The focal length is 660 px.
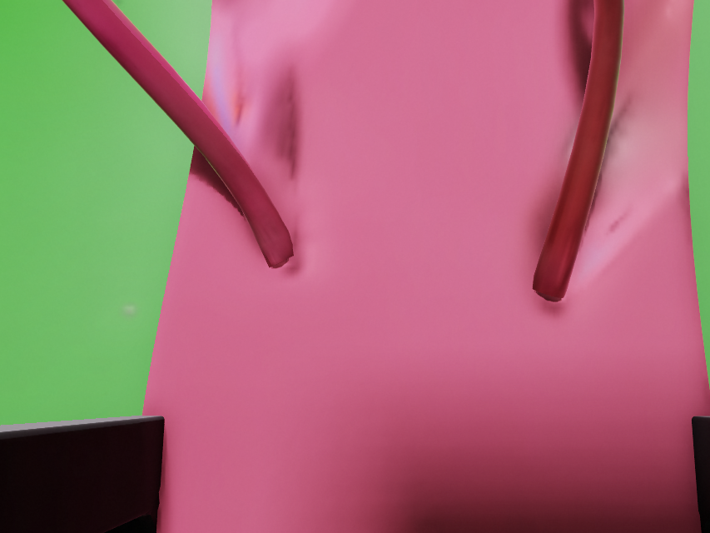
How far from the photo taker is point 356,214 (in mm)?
77

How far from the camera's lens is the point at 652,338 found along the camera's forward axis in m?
0.073

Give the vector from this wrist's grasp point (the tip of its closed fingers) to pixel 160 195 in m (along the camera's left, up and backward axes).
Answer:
(0.053, 0.042, -0.067)

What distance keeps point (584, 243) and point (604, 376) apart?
15mm

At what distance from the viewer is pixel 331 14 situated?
0.081m

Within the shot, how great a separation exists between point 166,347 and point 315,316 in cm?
1.7

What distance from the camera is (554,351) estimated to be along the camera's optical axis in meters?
0.073

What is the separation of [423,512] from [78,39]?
0.447 ft

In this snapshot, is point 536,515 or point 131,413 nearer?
point 536,515

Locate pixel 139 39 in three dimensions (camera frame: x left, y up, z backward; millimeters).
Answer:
(23, 24, -71)

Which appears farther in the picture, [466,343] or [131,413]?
[131,413]

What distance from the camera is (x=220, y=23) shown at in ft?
0.268

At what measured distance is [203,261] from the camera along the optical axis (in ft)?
0.254

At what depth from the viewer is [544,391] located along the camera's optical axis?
0.239 ft

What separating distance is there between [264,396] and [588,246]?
4.1 centimetres

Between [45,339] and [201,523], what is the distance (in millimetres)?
97

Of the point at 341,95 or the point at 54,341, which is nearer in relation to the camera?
the point at 341,95

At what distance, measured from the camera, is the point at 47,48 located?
6.14 inches

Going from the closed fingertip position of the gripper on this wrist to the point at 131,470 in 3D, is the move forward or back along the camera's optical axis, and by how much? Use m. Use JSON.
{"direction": "back", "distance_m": 0.020}

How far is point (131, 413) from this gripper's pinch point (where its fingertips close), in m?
0.087

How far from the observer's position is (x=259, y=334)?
0.248 feet

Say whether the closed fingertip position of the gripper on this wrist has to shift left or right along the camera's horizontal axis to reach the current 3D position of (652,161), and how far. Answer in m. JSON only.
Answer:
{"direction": "right", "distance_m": 0.026}

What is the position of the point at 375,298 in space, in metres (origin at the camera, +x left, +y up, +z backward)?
(-0.002, -0.004, -0.075)

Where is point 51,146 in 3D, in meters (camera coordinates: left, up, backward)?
(0.070, 0.028, -0.154)

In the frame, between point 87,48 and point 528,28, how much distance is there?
0.115 metres
